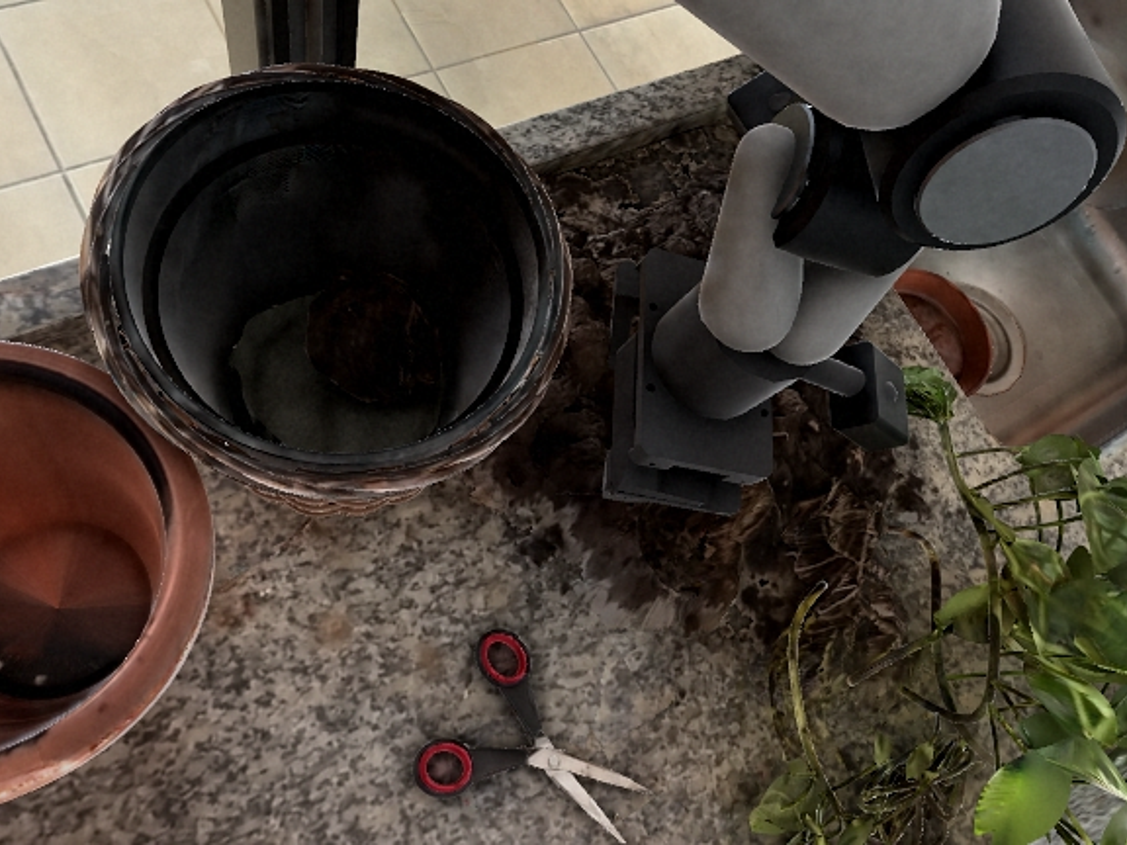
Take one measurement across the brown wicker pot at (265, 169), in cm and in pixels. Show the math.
Physical size ≈ 20.8 cm
Edge pixels: (111, 158), (539, 402)
Apparent size = √((539 - 111)² + (402 - 158)²) = 493 px
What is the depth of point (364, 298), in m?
0.466
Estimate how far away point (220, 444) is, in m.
0.337
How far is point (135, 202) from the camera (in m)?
0.358
